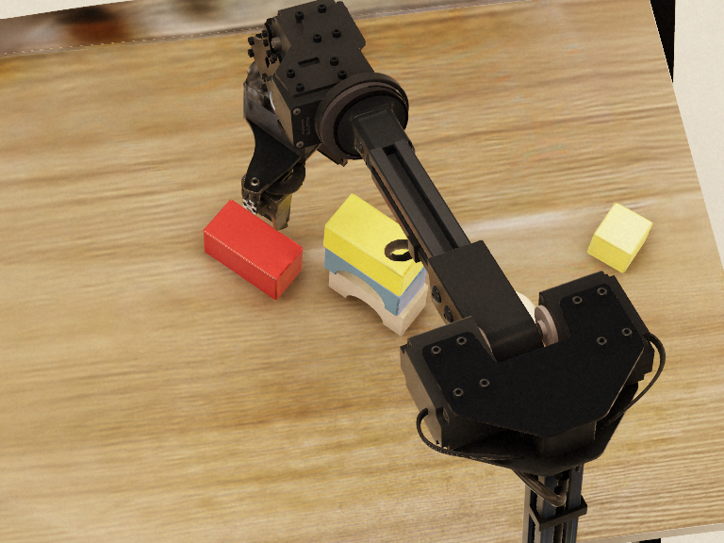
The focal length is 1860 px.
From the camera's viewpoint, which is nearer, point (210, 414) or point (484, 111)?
point (210, 414)

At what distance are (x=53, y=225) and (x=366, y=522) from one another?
11.63 inches

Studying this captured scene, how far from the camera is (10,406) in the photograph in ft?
3.931

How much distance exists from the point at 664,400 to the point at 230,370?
0.936ft

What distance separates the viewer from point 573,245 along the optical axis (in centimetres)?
126.9

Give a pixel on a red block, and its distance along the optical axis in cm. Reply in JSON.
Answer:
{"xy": [258, 261], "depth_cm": 121.7}

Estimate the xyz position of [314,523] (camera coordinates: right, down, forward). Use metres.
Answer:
(-0.030, 0.159, 1.173)

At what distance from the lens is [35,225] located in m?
1.256

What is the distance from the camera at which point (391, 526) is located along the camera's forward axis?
1.175 m

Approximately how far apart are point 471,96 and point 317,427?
0.901 feet

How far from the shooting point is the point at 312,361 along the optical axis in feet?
4.010

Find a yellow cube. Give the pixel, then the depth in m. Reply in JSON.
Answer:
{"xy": [618, 234], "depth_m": 1.243}

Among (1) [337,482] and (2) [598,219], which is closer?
(1) [337,482]

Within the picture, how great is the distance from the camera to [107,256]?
124.9 centimetres

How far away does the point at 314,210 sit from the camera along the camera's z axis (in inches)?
50.06

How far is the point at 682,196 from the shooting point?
4.233 ft

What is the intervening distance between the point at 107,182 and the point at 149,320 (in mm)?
108

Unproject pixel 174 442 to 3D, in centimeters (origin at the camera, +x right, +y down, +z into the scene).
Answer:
(-12.0, 11.0, 119.3)

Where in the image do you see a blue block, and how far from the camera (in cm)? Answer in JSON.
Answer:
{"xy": [387, 296], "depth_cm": 119.0}
